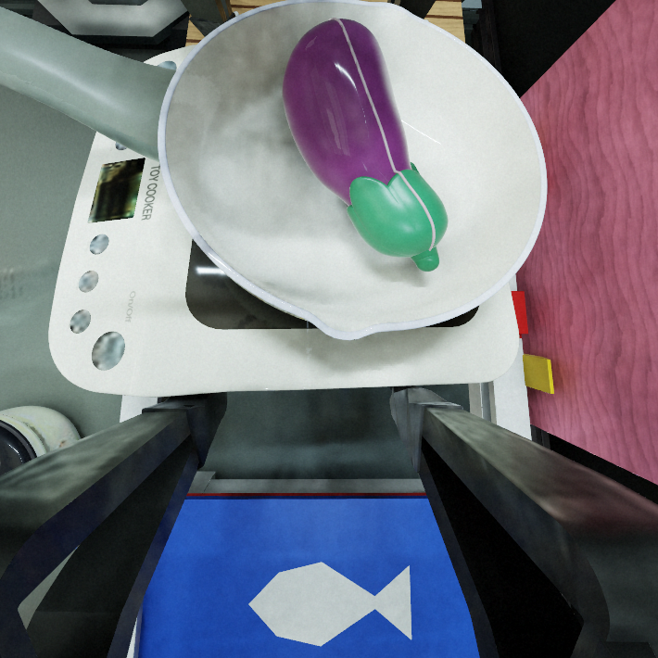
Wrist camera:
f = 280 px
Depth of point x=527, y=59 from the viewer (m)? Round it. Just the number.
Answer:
0.26
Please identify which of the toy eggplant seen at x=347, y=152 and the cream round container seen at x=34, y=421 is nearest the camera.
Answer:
toy eggplant
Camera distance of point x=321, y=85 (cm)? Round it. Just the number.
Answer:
7
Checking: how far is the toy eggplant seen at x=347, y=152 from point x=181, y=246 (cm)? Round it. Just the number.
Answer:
7
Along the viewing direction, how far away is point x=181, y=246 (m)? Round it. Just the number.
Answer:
0.09
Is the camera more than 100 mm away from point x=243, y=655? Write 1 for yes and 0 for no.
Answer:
1
